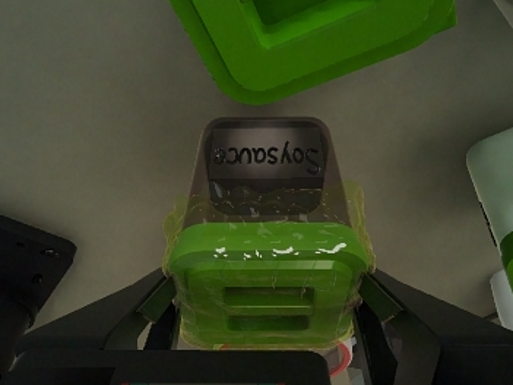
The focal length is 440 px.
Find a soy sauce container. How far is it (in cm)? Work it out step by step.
Location: (250, 205)
Edges: (164, 233), (368, 233)
Apparent size = 368 − 164 = 204 px
Physical size ≈ 7.1 cm
Depth = focal length × physical size / apparent size = 440 × 7.1 / 204 = 15.3 cm
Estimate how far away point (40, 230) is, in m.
0.296
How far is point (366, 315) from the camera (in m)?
0.165
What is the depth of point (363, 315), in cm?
16.5
